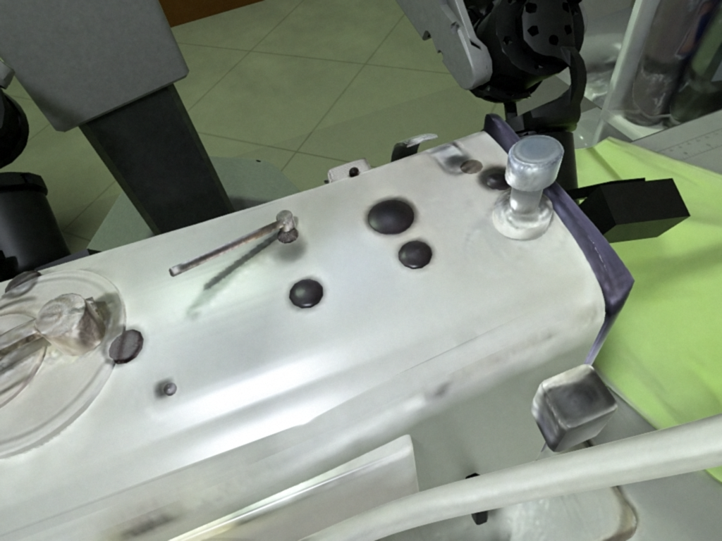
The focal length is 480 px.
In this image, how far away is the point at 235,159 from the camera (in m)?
1.118

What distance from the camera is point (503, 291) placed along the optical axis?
138mm

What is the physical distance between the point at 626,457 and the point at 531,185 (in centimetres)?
7.0

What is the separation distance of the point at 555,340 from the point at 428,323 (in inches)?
1.51

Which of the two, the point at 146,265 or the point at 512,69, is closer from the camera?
the point at 146,265

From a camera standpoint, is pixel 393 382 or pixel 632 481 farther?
pixel 393 382

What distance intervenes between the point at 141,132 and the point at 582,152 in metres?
0.510

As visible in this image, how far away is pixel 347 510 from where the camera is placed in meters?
0.163

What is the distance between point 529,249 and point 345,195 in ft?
0.203

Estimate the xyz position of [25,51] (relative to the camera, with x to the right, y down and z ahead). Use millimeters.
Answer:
(-330, -216, 477)

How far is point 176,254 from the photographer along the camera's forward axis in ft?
0.519

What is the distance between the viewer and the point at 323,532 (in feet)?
0.425

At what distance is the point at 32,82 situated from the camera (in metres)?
0.496

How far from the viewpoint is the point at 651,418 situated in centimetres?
31.4

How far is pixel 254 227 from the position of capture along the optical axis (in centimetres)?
16.1

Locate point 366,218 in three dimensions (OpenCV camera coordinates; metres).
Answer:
(0.002, -0.017, 0.155)

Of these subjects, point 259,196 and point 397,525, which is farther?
point 259,196
